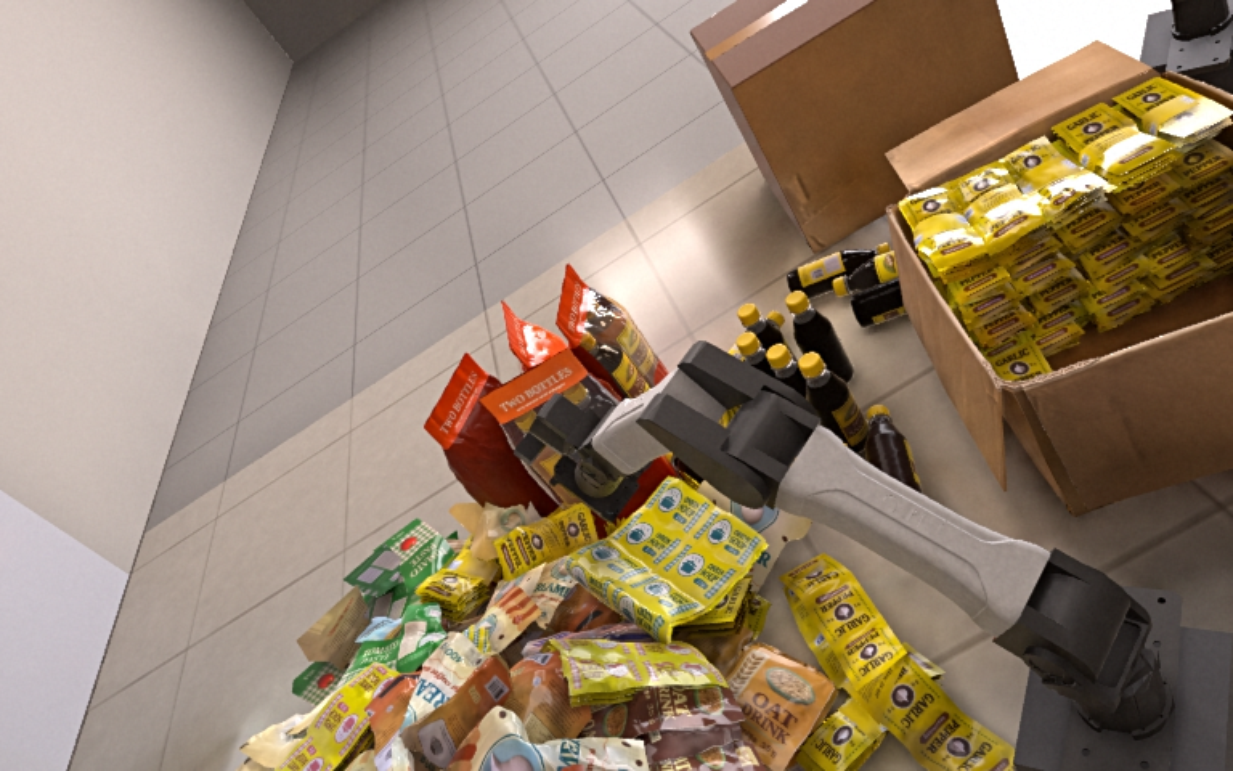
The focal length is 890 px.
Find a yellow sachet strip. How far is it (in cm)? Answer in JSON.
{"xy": [830, 622], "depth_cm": 107.3}
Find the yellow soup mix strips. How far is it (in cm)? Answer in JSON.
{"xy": [599, 680], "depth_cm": 94.0}
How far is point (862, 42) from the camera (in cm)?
140.9
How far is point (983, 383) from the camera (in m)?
0.957
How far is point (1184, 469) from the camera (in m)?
0.865
